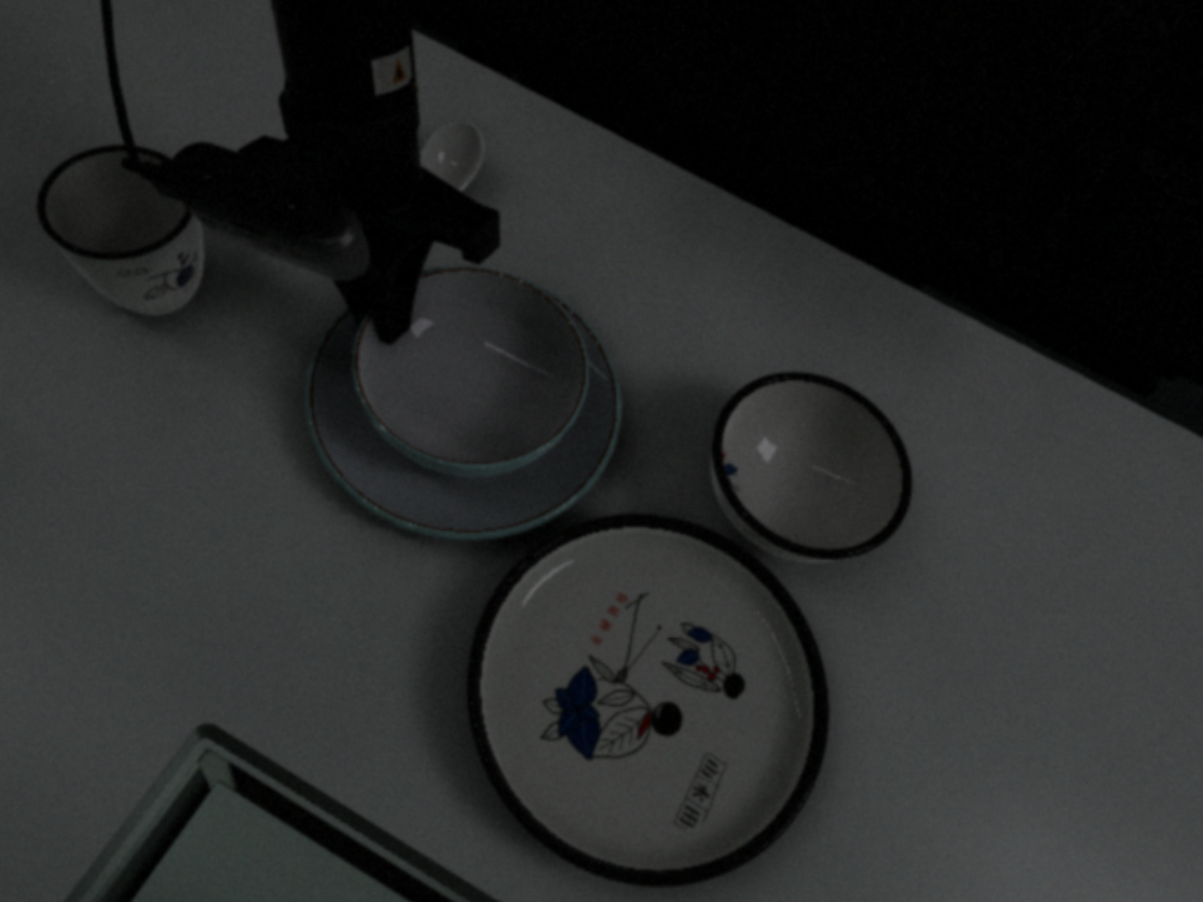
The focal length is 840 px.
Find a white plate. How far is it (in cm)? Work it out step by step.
Position in the image: (613, 703)
Opposite edges: (648, 514), (648, 885)
Span in the image = 885 − 514 = 371 px
Real span ≈ 18.7 cm
Depth = focal length × real span ÷ span in the image = 840 × 18.7 ÷ 371 = 42.3 cm
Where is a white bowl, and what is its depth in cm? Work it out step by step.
Position in the image: (814, 489)
Opposite edges: (710, 467), (910, 467)
Span in the image = 910 − 710 = 200 px
Real span ≈ 11.5 cm
Depth = focal length × real span ÷ span in the image = 840 × 11.5 ÷ 200 = 48.3 cm
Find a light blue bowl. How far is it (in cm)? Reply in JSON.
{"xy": [504, 377], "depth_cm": 50.3}
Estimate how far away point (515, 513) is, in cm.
46.7
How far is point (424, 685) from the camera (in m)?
0.43
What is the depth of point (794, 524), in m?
0.49
